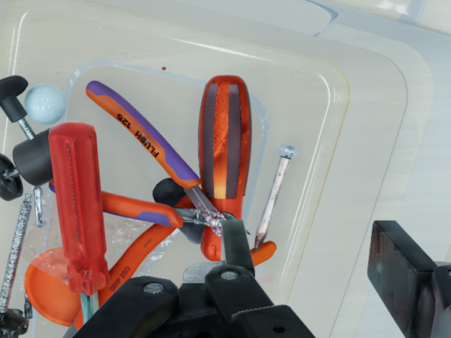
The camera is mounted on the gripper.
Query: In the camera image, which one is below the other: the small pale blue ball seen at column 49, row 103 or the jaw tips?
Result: In the camera image, the jaw tips are below the small pale blue ball seen at column 49, row 103.
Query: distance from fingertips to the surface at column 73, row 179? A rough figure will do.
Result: Around 15cm, I'd say.
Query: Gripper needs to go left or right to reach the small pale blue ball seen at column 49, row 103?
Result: Hmm, left.
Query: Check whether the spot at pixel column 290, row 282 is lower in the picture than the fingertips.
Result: Yes.
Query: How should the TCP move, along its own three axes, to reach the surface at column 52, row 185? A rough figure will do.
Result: Using the gripper's own axes, the move from the fingertips to the surface at column 52, row 185 is 13cm left, 3cm down and 15cm forward.
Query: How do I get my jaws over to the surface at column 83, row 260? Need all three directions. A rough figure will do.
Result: Approximately 11cm left, 6cm down and 11cm forward.
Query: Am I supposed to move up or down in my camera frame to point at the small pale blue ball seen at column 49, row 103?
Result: Up, toward the small pale blue ball seen at column 49, row 103.
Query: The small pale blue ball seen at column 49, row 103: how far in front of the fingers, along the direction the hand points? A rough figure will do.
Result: 14cm more.
